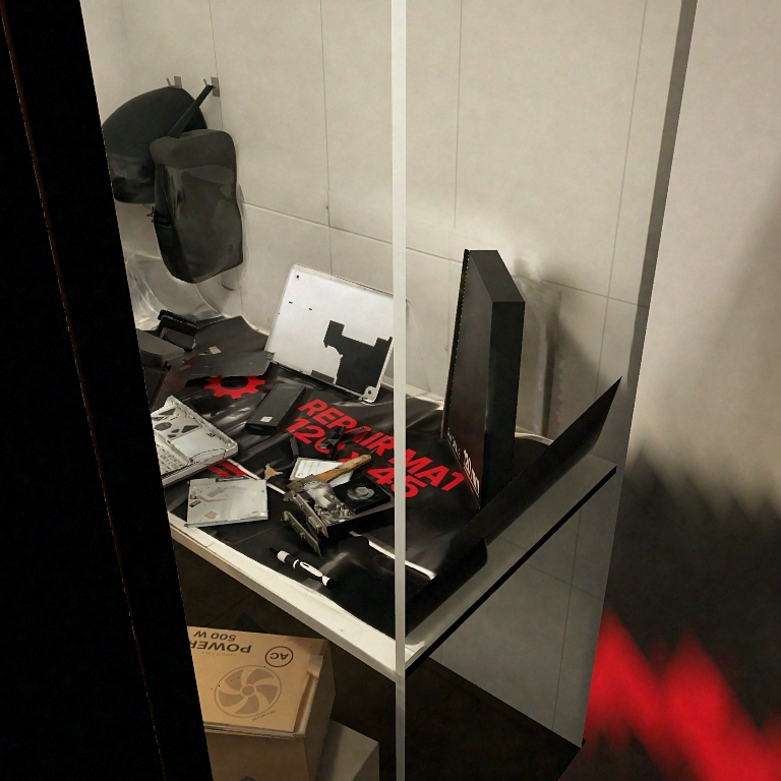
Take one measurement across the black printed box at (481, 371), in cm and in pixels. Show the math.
Real span: about 39.6 cm
Edge pixels: (472, 496), (491, 250)
Apparent span = sqrt((491 - 472)^2 + (496 - 250)^2) = 247 px
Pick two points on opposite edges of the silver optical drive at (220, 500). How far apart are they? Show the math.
Real span: about 12.7 cm
Edge pixels: (188, 503), (267, 497)
Apparent span = sqrt((267 - 188)^2 + (503 - 497)^2) = 79 px
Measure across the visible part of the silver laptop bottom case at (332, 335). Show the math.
Real span: about 21.8 cm
Edge pixels: (317, 382), (350, 281)
Apparent span = sqrt((350 - 317)^2 + (382 - 281)^2) = 106 px
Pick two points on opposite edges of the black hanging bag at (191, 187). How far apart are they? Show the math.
Real span: about 35.1 cm
Edge pixels: (185, 112), (199, 282)
Apparent span = sqrt((199 - 185)^2 + (282 - 112)^2) = 171 px
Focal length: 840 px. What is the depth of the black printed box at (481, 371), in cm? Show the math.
Depth = focal length * real span / apparent span = 840 * 39.6 / 247 = 134.7 cm
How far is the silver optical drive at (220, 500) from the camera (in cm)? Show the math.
Depth = focal length * real span / apparent span = 840 * 12.7 / 79 = 135.0 cm
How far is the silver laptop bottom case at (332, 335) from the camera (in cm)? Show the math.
Depth = focal length * real span / apparent span = 840 * 21.8 / 106 = 172.8 cm
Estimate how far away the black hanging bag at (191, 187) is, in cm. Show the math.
Depth = focal length * real span / apparent span = 840 * 35.1 / 171 = 172.4 cm
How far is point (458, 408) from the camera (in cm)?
141.1
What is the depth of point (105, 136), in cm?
173.9
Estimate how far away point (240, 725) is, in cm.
115.5
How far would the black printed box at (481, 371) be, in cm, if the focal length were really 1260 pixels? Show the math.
Depth = focal length * real span / apparent span = 1260 * 39.6 / 247 = 202.0 cm
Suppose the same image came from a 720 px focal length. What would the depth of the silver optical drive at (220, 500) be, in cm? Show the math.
Depth = focal length * real span / apparent span = 720 * 12.7 / 79 = 115.7 cm
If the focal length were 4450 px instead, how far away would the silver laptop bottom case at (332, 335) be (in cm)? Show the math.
Depth = focal length * real span / apparent span = 4450 * 21.8 / 106 = 915.2 cm
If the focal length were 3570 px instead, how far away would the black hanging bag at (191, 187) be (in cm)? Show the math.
Depth = focal length * real span / apparent span = 3570 * 35.1 / 171 = 732.8 cm
